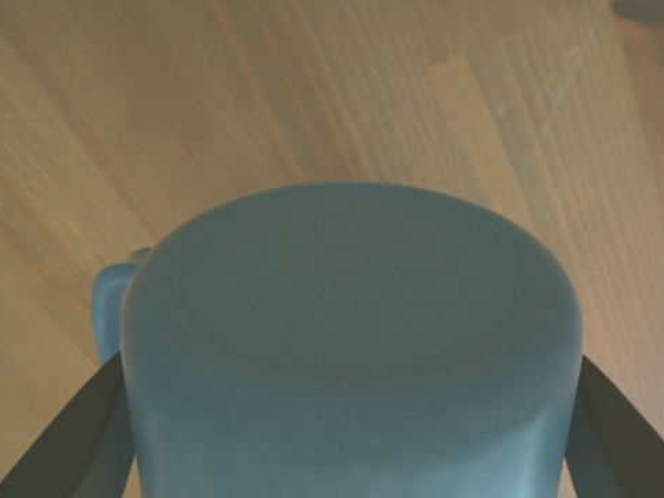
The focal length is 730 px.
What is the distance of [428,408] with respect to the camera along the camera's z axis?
97 mm

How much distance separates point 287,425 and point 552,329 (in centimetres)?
4.4

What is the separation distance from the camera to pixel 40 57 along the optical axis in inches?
7.49

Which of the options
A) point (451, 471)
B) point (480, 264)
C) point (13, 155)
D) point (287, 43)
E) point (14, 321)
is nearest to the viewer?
point (451, 471)

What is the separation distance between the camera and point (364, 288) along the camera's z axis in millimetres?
123

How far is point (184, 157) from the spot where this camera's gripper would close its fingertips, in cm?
8.6

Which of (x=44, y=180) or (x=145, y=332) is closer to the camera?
(x=145, y=332)

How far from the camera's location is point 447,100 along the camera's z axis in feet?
0.636

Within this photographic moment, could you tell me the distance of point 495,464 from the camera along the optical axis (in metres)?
0.103

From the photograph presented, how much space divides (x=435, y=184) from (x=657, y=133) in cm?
6.2

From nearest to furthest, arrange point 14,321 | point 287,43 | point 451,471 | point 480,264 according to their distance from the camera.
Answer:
1. point 451,471
2. point 480,264
3. point 287,43
4. point 14,321

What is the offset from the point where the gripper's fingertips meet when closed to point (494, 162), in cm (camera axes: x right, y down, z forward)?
(4.2, -4.7, 5.5)

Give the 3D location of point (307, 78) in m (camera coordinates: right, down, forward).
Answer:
(-0.006, -0.045, 0.191)

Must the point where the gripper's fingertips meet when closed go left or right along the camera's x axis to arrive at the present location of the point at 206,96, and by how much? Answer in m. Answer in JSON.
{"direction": "left", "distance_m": 0.037}

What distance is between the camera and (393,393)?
3.87 inches

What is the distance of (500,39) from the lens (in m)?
0.184

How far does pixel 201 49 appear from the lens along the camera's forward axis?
0.188 meters

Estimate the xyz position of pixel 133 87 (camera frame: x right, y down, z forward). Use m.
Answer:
(-0.052, -0.043, 0.194)

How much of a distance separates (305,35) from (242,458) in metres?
0.119

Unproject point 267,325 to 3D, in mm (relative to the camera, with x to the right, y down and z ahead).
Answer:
(-10, 12, 114)

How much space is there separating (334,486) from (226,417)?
0.056 ft

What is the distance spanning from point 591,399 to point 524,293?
0.078 feet

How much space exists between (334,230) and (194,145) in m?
0.078

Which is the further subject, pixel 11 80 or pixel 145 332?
pixel 11 80

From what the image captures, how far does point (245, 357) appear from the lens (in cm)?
10.7

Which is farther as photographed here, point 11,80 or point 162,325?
point 11,80

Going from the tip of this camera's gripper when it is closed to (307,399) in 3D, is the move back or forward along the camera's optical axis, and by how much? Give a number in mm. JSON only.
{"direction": "back", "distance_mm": 52}
